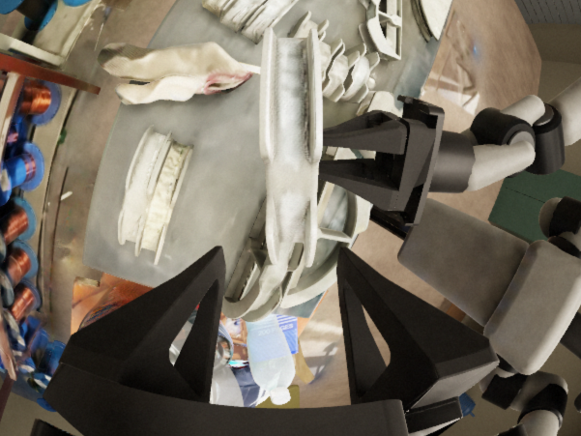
The gripper must shift which way to line up with the work glove located at x=163, y=70, left or right?
left

If the jaws kept going straight ahead, would they pass within 4 cm of the grey curved coil former located at x=294, y=88? Return a boolean.
False

Could you estimate how far point x=296, y=164 is from the fingertips of the gripper? Report lengths in cm. Round it. Number only.
6

What is the forward (approach-axis) distance from the jaw tips to the grey curved coil former located at x=294, y=88? Report lengths in cm. Round it. Number only.
8

How should I move, left or right, to get my gripper in line with point x=520, y=121?
right

is point x=362, y=163 left of the jaws
Return a boolean.
False

From the tips of the fingers, how far forward along the approach axis is the work glove located at x=163, y=70? Report lengths in cm. Round it. Number only.
23

What depth does the camera see point x=520, y=121 at? Report lengths in cm. Round it. Number only.
15

